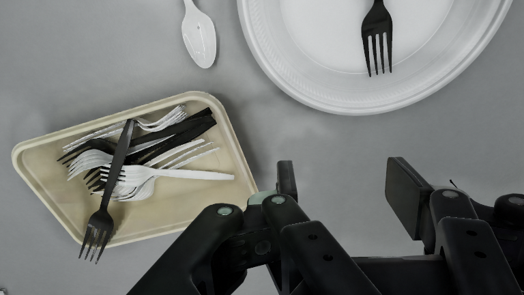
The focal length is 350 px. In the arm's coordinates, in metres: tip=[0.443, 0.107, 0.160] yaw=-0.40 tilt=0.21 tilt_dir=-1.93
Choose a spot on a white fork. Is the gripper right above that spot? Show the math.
White fork: pixel (134, 179)
Going straight down, the gripper lands at: (300, 53)
Error right in the image ≈ -0.182 m
Error up in the image ≈ -0.119 m
Image right, in the arm's axes = (cos(yaw), sin(yaw)) = (cos(-0.40), sin(-0.40)) = (0.921, -0.389)
Image up, in the arm's axes = (-sin(yaw), cos(yaw)) = (0.389, 0.921)
Move = error right × image right + error up × image up = -0.182 × (0.921, -0.389) + (-0.119) × (0.389, 0.921) = (-0.214, -0.039) m
Goal = tip + move = (0.443, 0.107) + (-0.214, -0.039) = (0.229, 0.068) m
Distance to move = √((-0.214)² + (-0.039)²) = 0.218 m
Lined up (within 0.02 m)? 0.218 ≥ 0.02, so no
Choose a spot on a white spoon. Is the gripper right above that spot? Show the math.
White spoon: pixel (199, 39)
Going straight down, the gripper lands at: (300, 53)
Error right in the image ≈ -0.094 m
Error up in the image ≈ 0.017 m
Image right, in the arm's axes = (cos(yaw), sin(yaw)) = (cos(-0.40), sin(-0.40)) = (0.921, -0.389)
Image up, in the arm's axes = (-sin(yaw), cos(yaw)) = (0.389, 0.921)
Move = error right × image right + error up × image up = -0.094 × (0.921, -0.389) + 0.017 × (0.389, 0.921) = (-0.080, 0.052) m
Goal = tip + move = (0.443, 0.107) + (-0.080, 0.052) = (0.363, 0.159) m
Distance to move = √((-0.080)² + 0.052²) = 0.095 m
Lined up (within 0.02 m)? 0.095 ≥ 0.02, so no
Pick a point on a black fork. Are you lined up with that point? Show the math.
Black fork: pixel (95, 219)
Going straight down, the gripper lands at: (300, 53)
Error right in the image ≈ -0.235 m
Error up in the image ≈ -0.168 m
Image right, in the arm's axes = (cos(yaw), sin(yaw)) = (cos(-0.40), sin(-0.40)) = (0.921, -0.389)
Image up, in the arm's axes = (-sin(yaw), cos(yaw)) = (0.389, 0.921)
Move = error right × image right + error up × image up = -0.235 × (0.921, -0.389) + (-0.168) × (0.389, 0.921) = (-0.282, -0.063) m
Goal = tip + move = (0.443, 0.107) + (-0.282, -0.063) = (0.161, 0.044) m
Distance to move = √((-0.282)² + (-0.063)²) = 0.289 m
Lined up (within 0.02 m)? 0.289 ≥ 0.02, so no
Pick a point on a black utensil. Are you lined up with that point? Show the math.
Black utensil: pixel (153, 135)
Going straight down, the gripper lands at: (300, 53)
Error right in the image ≈ -0.153 m
Error up in the image ≈ -0.074 m
Image right, in the arm's axes = (cos(yaw), sin(yaw)) = (cos(-0.40), sin(-0.40)) = (0.921, -0.389)
Image up, in the arm's axes = (-sin(yaw), cos(yaw)) = (0.389, 0.921)
Move = error right × image right + error up × image up = -0.153 × (0.921, -0.389) + (-0.074) × (0.389, 0.921) = (-0.170, -0.009) m
Goal = tip + move = (0.443, 0.107) + (-0.170, -0.009) = (0.273, 0.098) m
Distance to move = √((-0.170)² + (-0.009)²) = 0.170 m
Lined up (within 0.02 m)? 0.170 ≥ 0.02, so no
